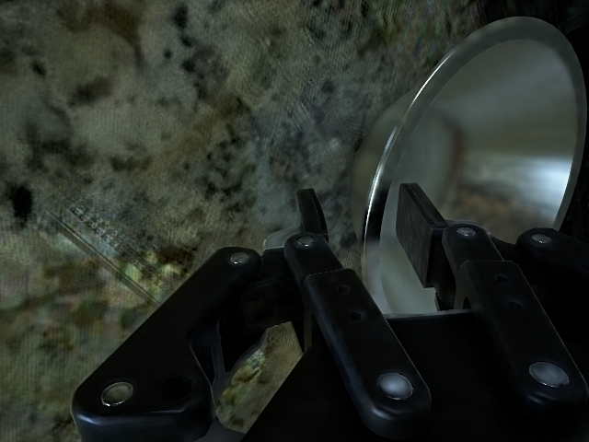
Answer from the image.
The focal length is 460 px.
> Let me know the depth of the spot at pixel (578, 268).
About 11.2cm
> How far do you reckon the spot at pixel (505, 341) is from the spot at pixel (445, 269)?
About 4.9cm
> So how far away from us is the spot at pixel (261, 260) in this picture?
About 12.0cm
